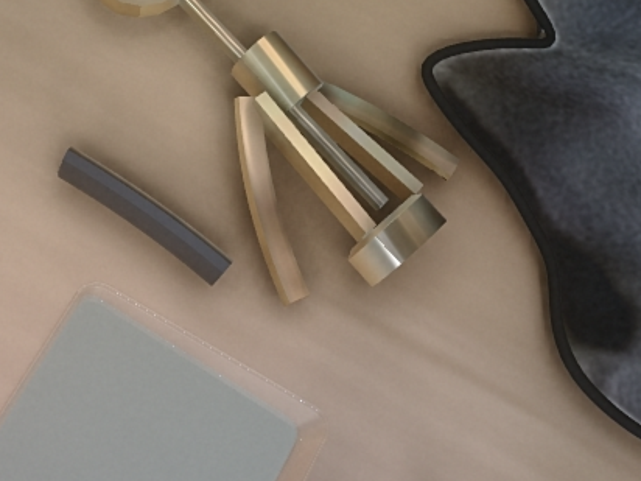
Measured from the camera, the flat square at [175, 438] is 0.364 m away.
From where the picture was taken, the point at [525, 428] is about 0.406 m away.
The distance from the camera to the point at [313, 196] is 0.408 m.
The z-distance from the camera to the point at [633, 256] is 0.421 m.
